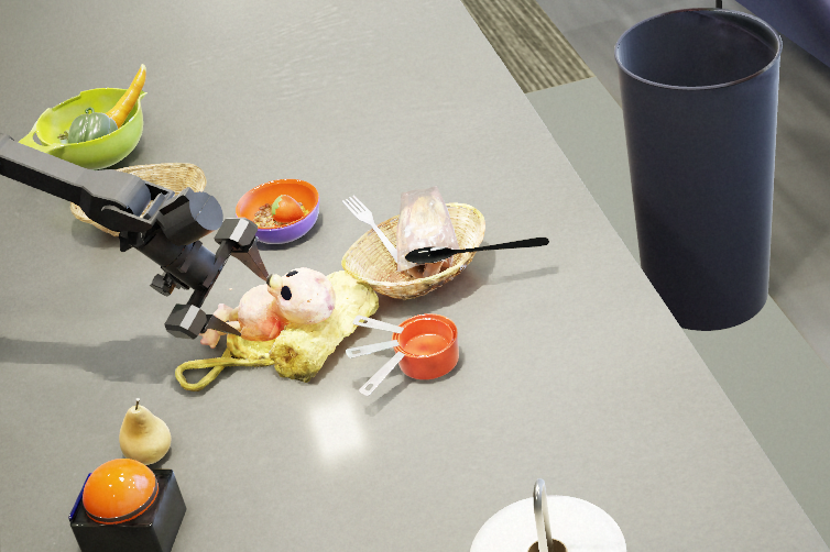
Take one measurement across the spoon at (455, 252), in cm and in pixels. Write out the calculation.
Actual span ≈ 20.5 cm
Edges: (405, 257), (543, 245)
Span in pixels = √((543 − 405)² + (257 − 245)²) = 139 px
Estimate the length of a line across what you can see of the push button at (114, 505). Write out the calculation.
Actual span ≈ 13.9 cm
Edges: (74, 505), (186, 505)
Span in pixels = 186 − 74 = 112 px
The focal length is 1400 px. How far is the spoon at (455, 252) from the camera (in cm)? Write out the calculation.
Distance from the camera = focal length × actual span / span in pixels = 1400 × 20.5 / 139 = 206.5 cm
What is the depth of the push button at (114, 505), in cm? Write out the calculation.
Distance from the camera = focal length × actual span / span in pixels = 1400 × 13.9 / 112 = 173.8 cm
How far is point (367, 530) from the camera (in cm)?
174.2
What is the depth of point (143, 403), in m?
1.986
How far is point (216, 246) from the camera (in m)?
2.274
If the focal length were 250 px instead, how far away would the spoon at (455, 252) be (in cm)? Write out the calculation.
Distance from the camera = focal length × actual span / span in pixels = 250 × 20.5 / 139 = 36.9 cm
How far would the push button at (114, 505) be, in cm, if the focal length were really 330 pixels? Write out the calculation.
Distance from the camera = focal length × actual span / span in pixels = 330 × 13.9 / 112 = 41.0 cm
